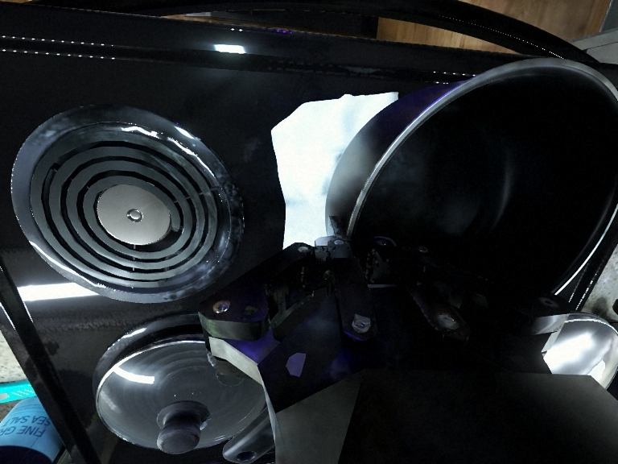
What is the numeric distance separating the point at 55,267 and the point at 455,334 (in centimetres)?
32.3

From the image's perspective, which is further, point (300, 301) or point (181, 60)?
point (181, 60)

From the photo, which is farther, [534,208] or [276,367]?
[534,208]

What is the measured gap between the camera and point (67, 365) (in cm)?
28.6

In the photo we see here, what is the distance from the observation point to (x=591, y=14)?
1.135 meters

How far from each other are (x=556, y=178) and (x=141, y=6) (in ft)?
1.251

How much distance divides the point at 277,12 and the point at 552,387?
1079 mm

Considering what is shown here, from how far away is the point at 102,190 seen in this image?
0.216 m

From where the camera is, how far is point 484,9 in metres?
0.282

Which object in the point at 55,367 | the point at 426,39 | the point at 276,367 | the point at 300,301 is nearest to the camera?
the point at 276,367

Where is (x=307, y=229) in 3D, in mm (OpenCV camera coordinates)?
(-1, -3, 271)

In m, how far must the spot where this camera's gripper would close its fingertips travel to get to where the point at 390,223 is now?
0.084

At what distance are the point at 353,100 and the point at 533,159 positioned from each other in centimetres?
15.6

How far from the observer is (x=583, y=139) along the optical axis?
0.167m

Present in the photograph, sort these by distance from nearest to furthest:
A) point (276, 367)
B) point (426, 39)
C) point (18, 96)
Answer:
1. point (276, 367)
2. point (18, 96)
3. point (426, 39)

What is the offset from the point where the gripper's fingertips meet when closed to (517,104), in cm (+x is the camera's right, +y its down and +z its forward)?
(12.5, -8.9, 0.9)

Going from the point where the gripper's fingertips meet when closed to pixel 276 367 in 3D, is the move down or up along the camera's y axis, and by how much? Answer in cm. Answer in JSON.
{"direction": "down", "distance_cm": 3.9}

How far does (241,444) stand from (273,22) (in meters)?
1.057

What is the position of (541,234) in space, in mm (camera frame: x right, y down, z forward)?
(195, 2, 213)

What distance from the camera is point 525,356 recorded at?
0.243ft

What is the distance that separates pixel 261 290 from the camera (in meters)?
0.093

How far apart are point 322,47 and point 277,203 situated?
0.454ft

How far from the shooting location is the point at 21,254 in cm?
23.3

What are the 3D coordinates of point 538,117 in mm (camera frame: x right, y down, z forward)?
(162, -81, 180)

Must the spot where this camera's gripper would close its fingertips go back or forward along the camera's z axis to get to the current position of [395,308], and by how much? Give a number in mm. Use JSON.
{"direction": "back", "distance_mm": 84}

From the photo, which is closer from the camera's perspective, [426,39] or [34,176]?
[34,176]

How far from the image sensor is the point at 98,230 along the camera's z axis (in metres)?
0.228
